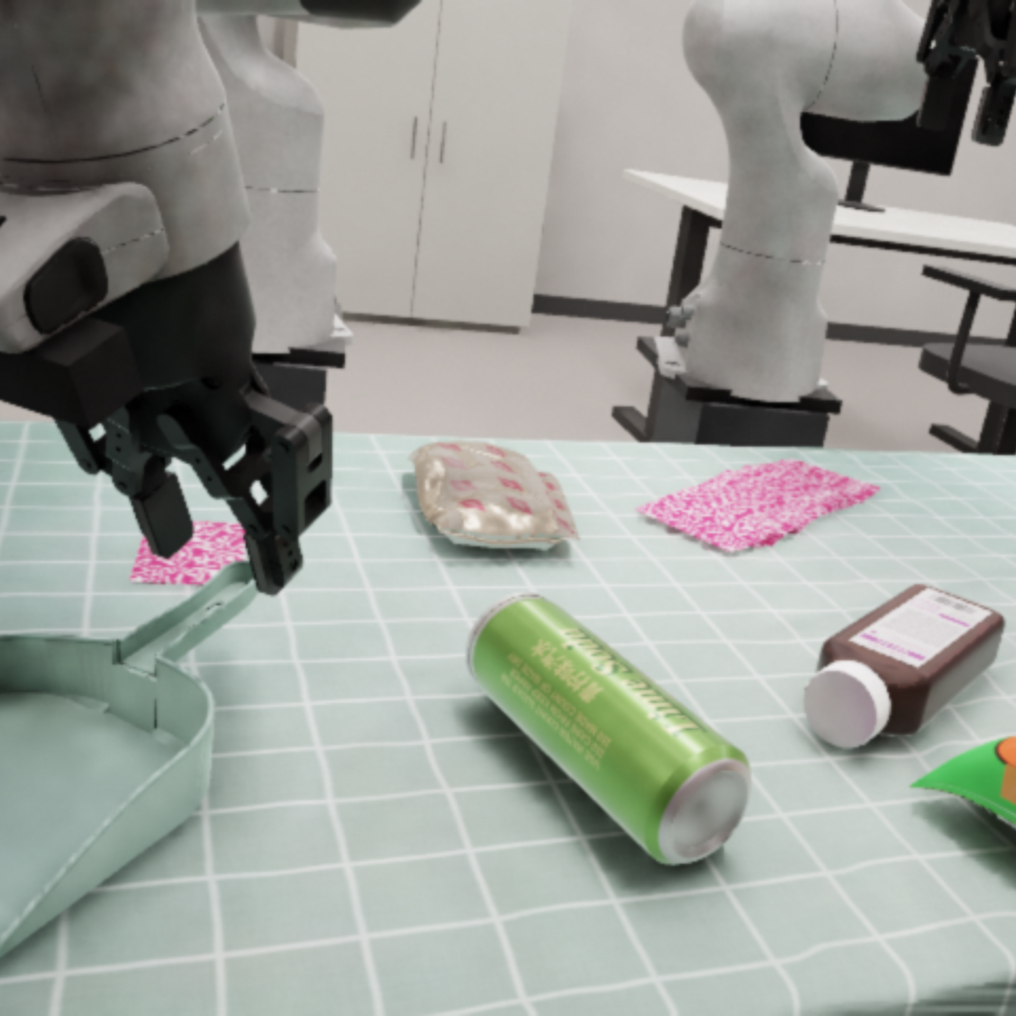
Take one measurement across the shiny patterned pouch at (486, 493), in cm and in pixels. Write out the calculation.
Actual size ≈ 9.8 cm
Endpoints: (417, 491), (564, 497)
Size in the image = √((564 - 417)² + (497 - 491)²) = 147 px
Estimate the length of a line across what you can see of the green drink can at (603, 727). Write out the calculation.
Actual size ≈ 5.3 cm
Endpoints: (563, 770), (649, 679)
Size in the image = √((649 - 563)² + (770 - 679)²) = 125 px
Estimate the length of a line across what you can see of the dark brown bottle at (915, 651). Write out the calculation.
Actual size ≈ 6.5 cm
Endpoints: (876, 608), (956, 696)
Size in the image = √((956 - 876)² + (696 - 608)²) = 119 px
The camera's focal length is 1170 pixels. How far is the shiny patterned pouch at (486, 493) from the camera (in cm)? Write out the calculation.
Depth = focal length · actual size / size in the image = 1170 · 9.8 / 147 = 78.0 cm
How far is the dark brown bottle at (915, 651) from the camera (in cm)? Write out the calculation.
Depth = focal length · actual size / size in the image = 1170 · 6.5 / 119 = 63.9 cm
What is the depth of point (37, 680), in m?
0.51
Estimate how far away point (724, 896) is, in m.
0.46
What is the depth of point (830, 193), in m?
1.14
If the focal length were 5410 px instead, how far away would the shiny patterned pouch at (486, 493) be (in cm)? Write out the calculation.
Depth = focal length · actual size / size in the image = 5410 · 9.8 / 147 = 360.7 cm
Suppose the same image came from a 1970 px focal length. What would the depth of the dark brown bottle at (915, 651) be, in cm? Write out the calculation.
Depth = focal length · actual size / size in the image = 1970 · 6.5 / 119 = 107.6 cm
